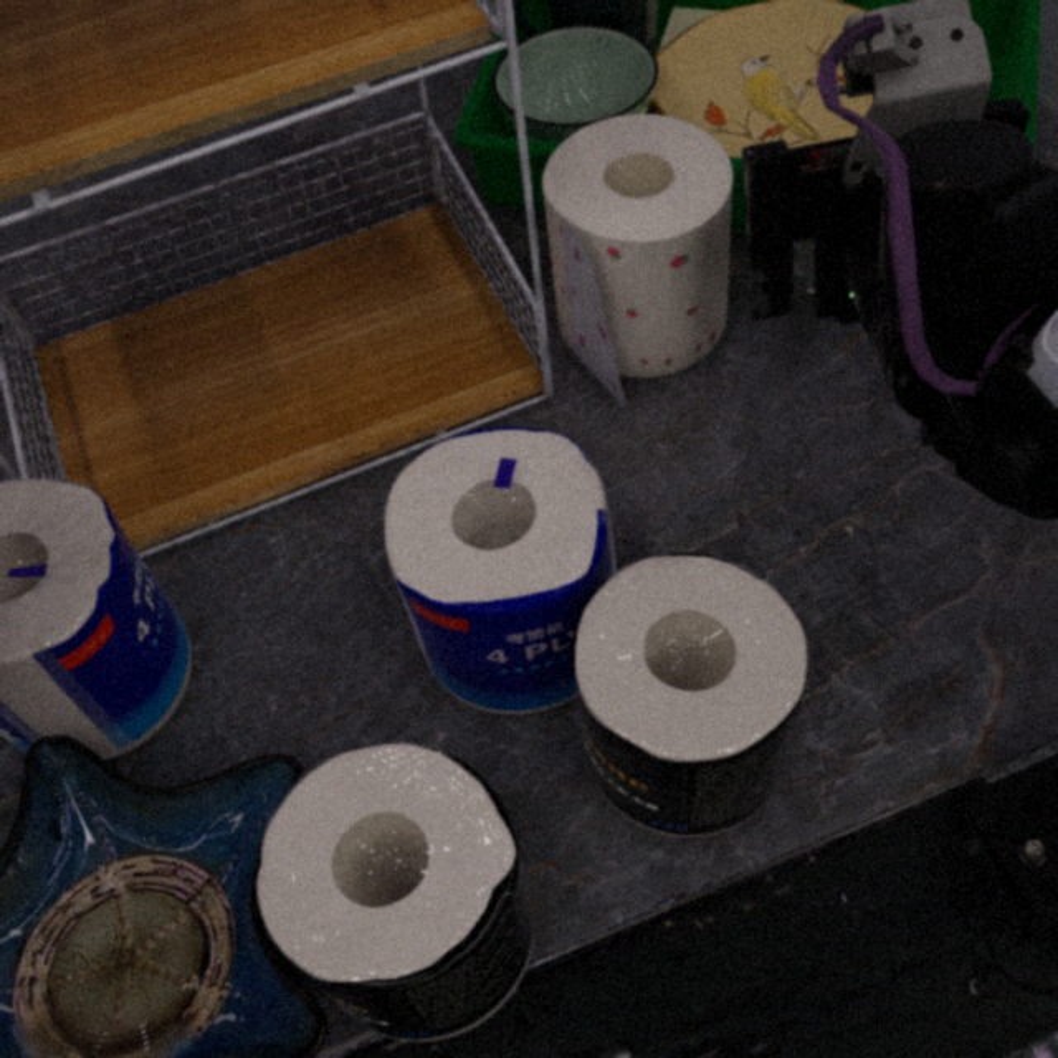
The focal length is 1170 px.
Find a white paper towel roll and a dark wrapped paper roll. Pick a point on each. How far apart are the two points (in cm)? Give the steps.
White paper towel roll: pixel (657, 318), depth ≈ 69.2 cm
Dark wrapped paper roll: pixel (395, 921), depth ≈ 45.6 cm
Gap in the image plane ≈ 30.4 cm
Depth gap = 69.2 − 45.6 = 23.6 cm
Distance = √(gap in the image plane² + depth gap²) = √(30.4² + 23.6²) = 38.5 cm
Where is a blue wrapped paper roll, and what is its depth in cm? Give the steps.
Pixel: (509, 506)
Edges: (481, 430), (525, 714)
Size in the image = √((525 − 481)² + (714 − 430)²) = 287 px
Actual size ≈ 14.7 cm
Distance = focal length × actual size ÷ size in the image = 1170 × 14.7 ÷ 287 = 59.9 cm
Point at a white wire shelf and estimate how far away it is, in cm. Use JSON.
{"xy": [42, 202], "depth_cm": 50.3}
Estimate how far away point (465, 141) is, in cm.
78.2
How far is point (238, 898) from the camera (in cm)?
55.9
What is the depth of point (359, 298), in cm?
78.0
